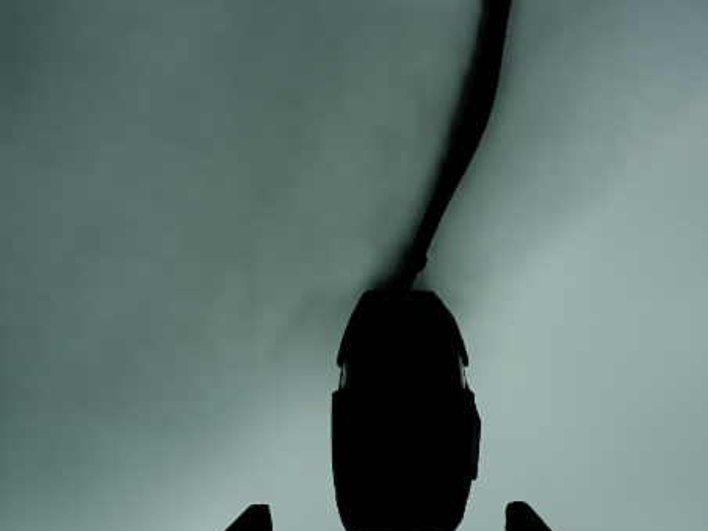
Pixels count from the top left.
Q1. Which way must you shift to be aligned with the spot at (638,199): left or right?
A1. right

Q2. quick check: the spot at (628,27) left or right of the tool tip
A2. right

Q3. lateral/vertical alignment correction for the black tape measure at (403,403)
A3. right: 0 inches; up: 1 inch

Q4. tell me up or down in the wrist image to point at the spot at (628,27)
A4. up

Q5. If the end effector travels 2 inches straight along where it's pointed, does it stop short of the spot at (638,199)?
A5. yep

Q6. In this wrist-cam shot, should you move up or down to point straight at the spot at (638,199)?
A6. up

